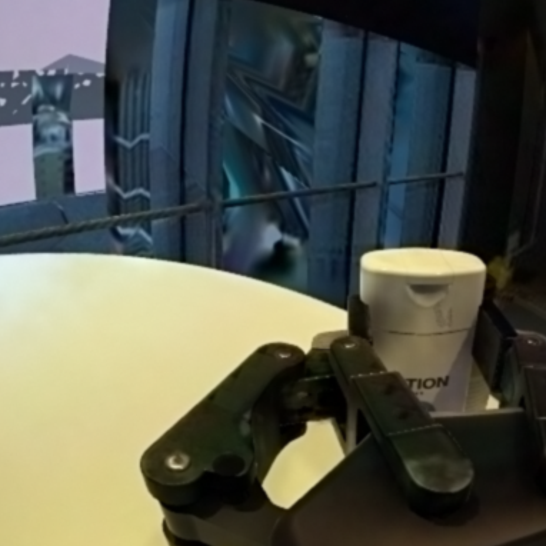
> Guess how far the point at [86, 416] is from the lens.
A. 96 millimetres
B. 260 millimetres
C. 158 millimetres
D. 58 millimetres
B. 260 millimetres
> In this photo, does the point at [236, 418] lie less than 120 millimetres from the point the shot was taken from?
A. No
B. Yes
B. Yes
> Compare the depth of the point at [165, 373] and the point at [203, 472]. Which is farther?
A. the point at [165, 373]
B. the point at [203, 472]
A. the point at [165, 373]
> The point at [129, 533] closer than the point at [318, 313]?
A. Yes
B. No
A. Yes
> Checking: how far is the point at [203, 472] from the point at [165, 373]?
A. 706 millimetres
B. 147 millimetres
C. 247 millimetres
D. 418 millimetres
C. 247 millimetres
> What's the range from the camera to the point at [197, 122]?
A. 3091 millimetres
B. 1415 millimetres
B. 1415 millimetres
